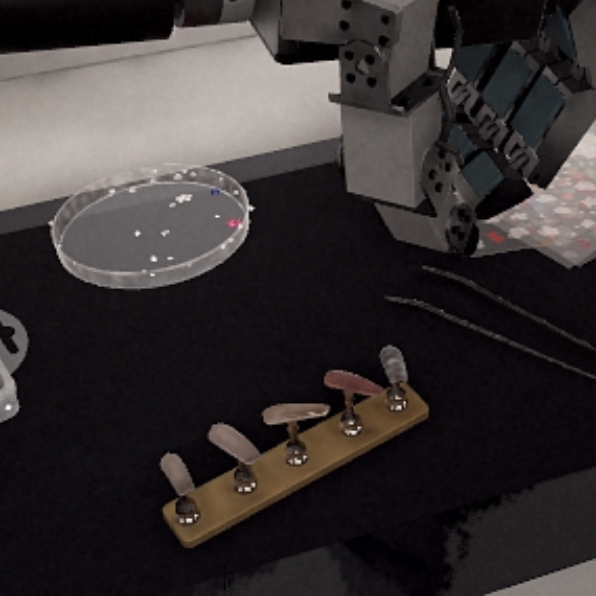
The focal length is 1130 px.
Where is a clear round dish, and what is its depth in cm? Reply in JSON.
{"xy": [88, 256], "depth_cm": 57.6}
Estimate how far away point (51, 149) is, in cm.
67.4
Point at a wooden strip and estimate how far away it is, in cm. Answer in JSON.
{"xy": [295, 465], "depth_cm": 44.5}
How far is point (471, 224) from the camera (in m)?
0.497
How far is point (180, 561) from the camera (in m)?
0.414
